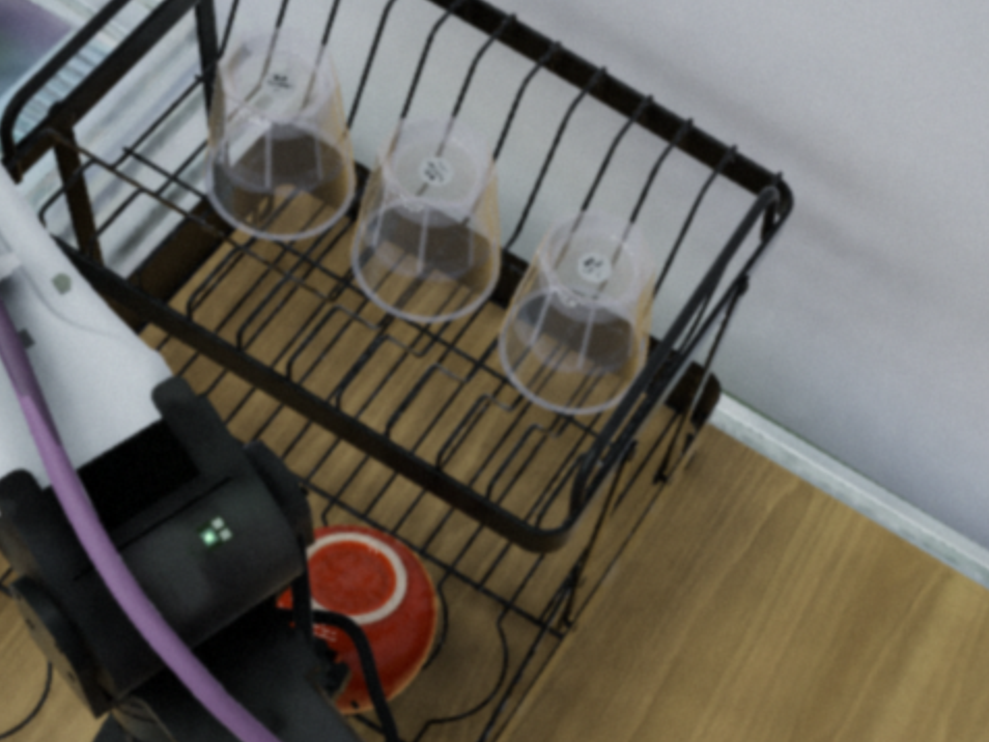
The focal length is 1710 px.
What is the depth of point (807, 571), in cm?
93.5
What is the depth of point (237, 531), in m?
0.501
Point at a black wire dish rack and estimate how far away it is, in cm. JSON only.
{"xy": [687, 378], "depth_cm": 91.0}
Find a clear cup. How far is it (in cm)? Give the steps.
Pixel: (446, 166)
Edge pixels: (425, 116), (425, 323)
Apparent span = 323 - 116 = 207 px
True span ≈ 8.9 cm
Distance from the camera = focal length · true span / apparent span = 1710 · 8.9 / 207 = 73.5 cm
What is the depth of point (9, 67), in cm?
97.7
